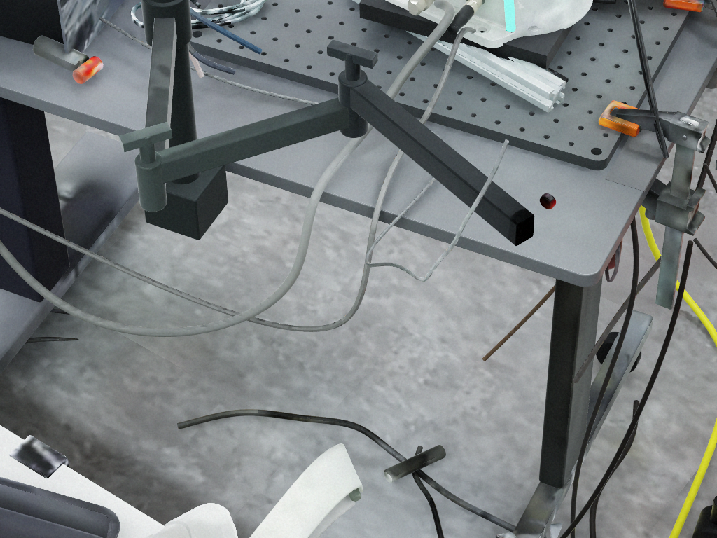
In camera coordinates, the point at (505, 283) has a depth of 2.85 meters.
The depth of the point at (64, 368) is 2.76 meters.
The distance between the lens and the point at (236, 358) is 2.76 meters.
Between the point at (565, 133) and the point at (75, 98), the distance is 0.49 meters.
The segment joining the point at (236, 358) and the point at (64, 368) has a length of 0.24 meters.
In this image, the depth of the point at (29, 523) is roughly 1.60 meters.
